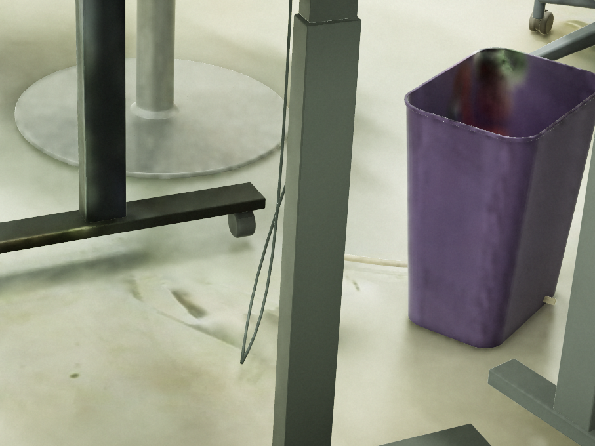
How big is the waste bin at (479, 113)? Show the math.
True span ≈ 51.0 cm
Edges: (445, 336), (514, 49)
Span in pixels = √((514 − 445)² + (336 − 49)²) = 295 px
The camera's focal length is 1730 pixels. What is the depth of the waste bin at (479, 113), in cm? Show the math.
Distance from the camera = focal length × true span ÷ span in pixels = 1730 × 51.0 ÷ 295 = 299.1 cm
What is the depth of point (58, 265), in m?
3.02
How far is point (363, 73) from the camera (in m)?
3.83
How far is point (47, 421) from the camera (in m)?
2.63
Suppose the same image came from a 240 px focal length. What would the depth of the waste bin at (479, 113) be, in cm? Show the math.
Distance from the camera = focal length × true span ÷ span in pixels = 240 × 51.0 ÷ 295 = 41.5 cm
